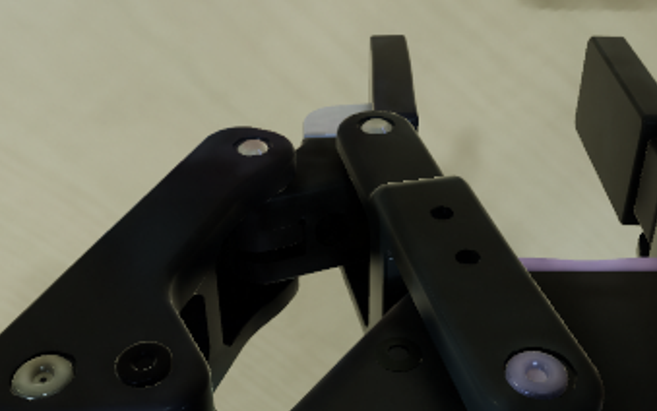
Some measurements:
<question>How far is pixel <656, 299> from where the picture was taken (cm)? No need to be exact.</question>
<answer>About 10 cm.</answer>
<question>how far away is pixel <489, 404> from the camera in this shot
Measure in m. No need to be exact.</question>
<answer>About 0.07 m.</answer>
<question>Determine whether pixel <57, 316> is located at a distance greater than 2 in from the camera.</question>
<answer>Yes.</answer>
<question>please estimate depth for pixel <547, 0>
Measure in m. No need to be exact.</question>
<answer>About 0.23 m.</answer>
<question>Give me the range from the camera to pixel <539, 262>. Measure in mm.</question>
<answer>About 102 mm.</answer>
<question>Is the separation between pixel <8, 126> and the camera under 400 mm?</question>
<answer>Yes.</answer>
